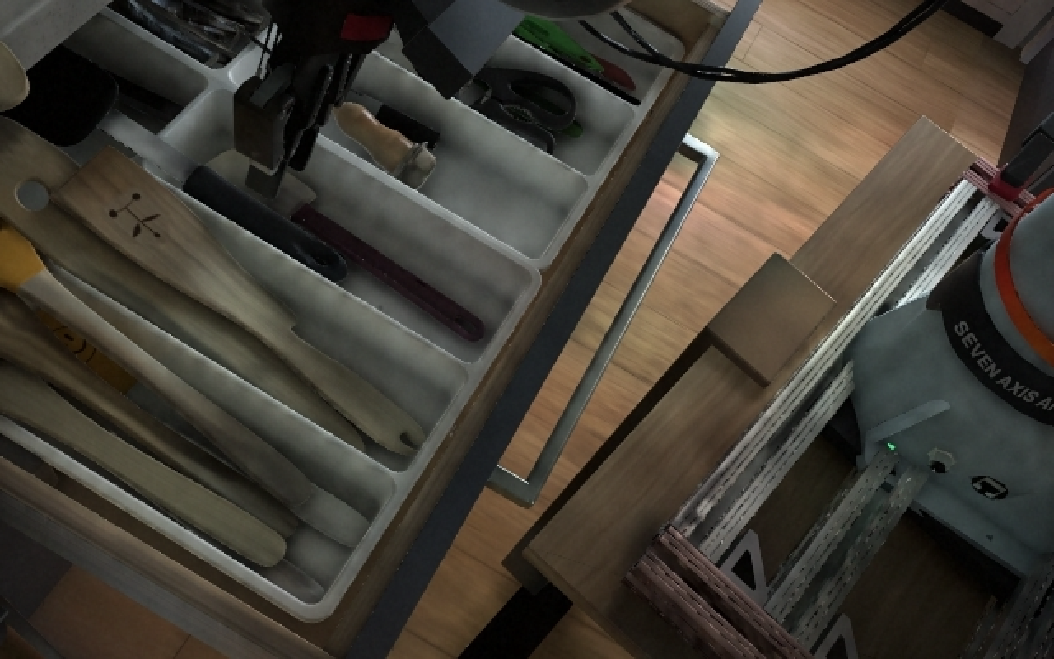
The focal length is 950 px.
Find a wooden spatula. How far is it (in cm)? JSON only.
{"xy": [129, 213], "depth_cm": 61.7}
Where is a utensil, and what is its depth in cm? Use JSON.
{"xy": [242, 450], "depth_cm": 58.7}
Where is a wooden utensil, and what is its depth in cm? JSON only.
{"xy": [106, 452], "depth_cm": 55.6}
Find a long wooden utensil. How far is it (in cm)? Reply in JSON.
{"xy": [15, 313], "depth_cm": 56.9}
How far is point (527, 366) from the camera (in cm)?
57.1
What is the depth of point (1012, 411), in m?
0.597
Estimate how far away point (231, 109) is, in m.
0.702
